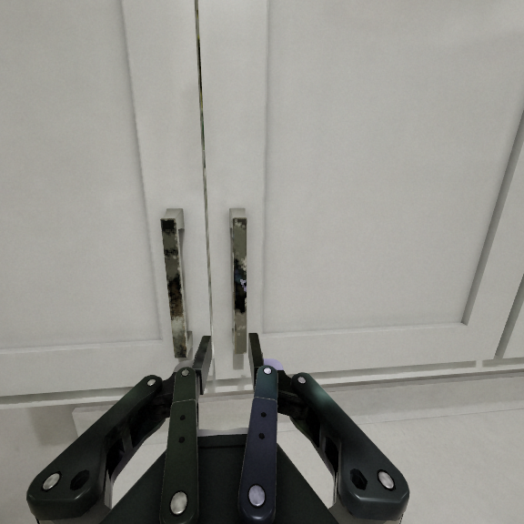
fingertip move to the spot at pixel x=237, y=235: Right by 0.006 metres, then up by 0.086 metres, then forward by 0.033 metres
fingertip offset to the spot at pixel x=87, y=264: Left by 0.149 metres, then up by 0.053 metres, then forward by 0.059 metres
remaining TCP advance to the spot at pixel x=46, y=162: 0.057 metres
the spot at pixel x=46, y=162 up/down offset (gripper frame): Up by 0.149 metres
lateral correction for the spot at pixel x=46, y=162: Left by 0.167 metres
